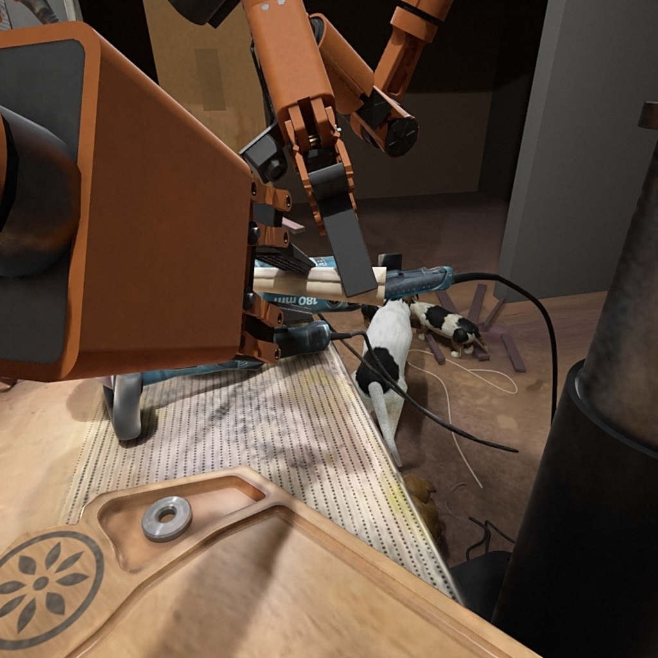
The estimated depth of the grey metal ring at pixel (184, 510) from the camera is 370 mm.
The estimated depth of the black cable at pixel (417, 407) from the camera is 797 mm.
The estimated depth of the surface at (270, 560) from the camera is 326 mm.
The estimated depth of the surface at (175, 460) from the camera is 445 mm.
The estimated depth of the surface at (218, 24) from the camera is 429 mm.
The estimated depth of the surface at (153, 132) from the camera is 117 mm.
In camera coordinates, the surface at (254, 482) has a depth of 392 mm.
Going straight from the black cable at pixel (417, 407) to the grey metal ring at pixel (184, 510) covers 515 mm.
